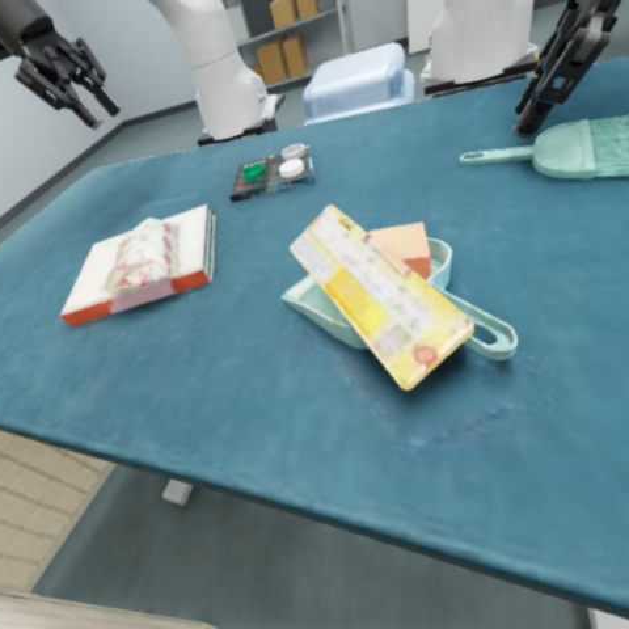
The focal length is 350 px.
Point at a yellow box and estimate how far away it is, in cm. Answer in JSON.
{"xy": [392, 296], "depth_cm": 26.8}
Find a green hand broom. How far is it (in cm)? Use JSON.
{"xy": [587, 138], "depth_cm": 39.5}
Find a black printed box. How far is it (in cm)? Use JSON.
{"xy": [237, 189], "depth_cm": 57.9}
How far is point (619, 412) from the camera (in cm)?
21.8
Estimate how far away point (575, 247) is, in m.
0.312
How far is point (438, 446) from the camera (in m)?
0.235
